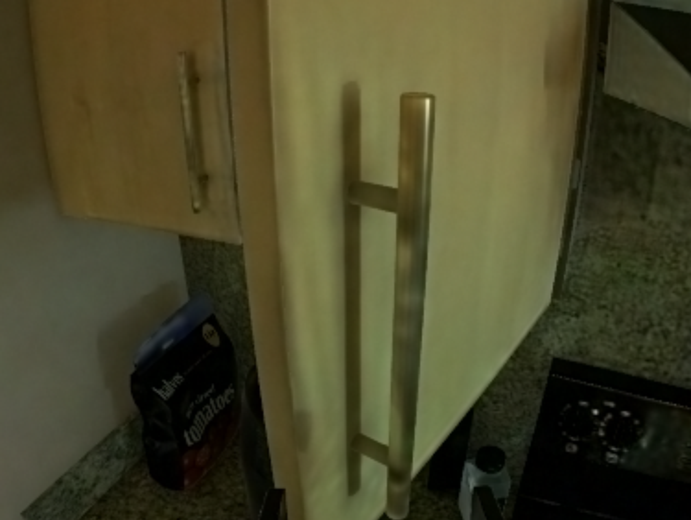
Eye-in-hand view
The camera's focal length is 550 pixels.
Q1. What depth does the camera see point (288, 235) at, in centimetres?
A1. Approximately 18.5cm.

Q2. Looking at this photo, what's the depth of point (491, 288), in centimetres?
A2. Approximately 37.9cm.

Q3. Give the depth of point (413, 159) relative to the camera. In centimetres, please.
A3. Approximately 18.4cm.

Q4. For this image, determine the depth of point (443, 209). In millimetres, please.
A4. Approximately 280mm.

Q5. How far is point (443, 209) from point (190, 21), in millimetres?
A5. Approximately 491mm.

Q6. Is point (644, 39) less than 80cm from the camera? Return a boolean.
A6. True

